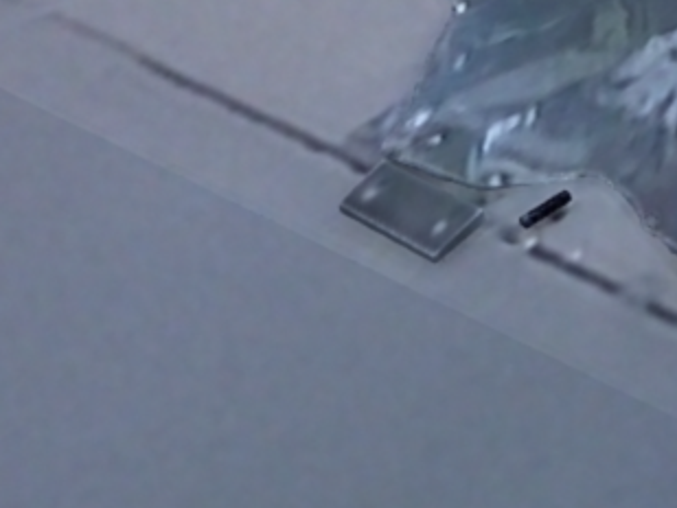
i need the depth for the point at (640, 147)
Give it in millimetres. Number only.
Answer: 895
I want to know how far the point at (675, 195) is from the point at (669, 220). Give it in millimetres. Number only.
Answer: 12
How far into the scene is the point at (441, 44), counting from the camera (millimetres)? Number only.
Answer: 975
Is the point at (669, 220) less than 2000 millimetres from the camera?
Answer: Yes.
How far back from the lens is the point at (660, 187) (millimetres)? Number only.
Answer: 877
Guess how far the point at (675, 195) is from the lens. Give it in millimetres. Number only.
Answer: 869
